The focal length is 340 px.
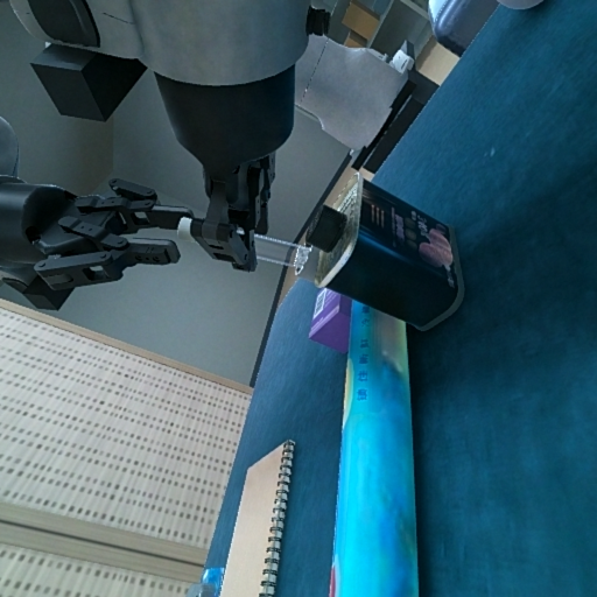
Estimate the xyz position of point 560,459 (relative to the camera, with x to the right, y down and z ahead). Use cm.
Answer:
(10.8, 6.6, 14.1)

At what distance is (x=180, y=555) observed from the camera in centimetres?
77.2

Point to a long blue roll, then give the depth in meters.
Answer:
[362,505], 0.186 meters

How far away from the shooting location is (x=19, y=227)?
0.291m

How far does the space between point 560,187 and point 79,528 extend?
986mm

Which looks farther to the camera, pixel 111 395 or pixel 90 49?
pixel 111 395

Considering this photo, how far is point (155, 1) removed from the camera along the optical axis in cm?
12.7

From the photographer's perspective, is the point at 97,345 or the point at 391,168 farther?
the point at 97,345

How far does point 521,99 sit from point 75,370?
113.4 cm

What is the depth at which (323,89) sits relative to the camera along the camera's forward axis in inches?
22.30

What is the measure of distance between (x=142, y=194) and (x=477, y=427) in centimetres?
33.7

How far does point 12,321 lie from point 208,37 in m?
1.186

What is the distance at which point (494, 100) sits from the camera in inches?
11.77

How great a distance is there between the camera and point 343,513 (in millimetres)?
191

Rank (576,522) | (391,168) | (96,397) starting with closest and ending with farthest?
(576,522) → (391,168) → (96,397)

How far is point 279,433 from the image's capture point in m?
0.475

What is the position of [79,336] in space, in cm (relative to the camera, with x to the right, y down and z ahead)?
(-67.6, 11.7, 105.7)

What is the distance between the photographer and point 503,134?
26.8 cm

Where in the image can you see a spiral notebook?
(264, 546)
